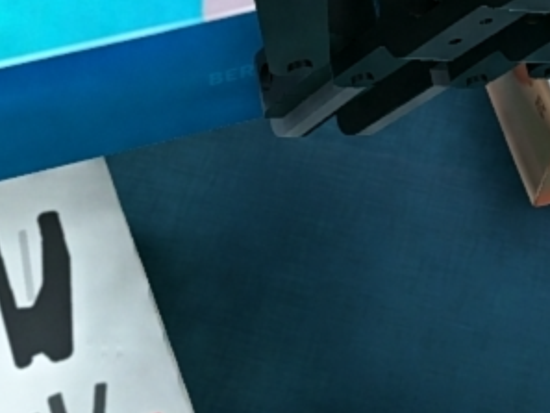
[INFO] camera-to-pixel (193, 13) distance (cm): 25
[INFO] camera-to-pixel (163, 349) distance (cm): 30
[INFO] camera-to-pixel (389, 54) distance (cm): 21
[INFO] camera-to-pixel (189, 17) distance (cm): 25
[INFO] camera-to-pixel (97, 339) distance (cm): 30
